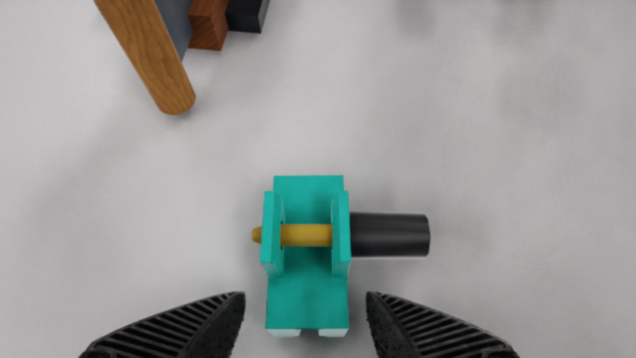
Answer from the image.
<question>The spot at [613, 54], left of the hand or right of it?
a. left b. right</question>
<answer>b</answer>
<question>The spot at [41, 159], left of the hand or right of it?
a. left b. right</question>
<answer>a</answer>
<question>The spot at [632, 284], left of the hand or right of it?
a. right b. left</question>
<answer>a</answer>
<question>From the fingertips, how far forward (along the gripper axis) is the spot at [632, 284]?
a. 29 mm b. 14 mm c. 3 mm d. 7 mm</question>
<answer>a</answer>
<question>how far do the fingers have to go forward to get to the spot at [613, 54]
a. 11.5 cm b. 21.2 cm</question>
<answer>a</answer>
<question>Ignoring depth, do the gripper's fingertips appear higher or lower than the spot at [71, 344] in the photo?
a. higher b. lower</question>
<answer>a</answer>
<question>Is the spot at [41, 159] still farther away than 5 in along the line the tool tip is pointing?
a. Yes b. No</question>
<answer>b</answer>
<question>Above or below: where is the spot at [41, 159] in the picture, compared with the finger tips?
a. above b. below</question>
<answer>a</answer>
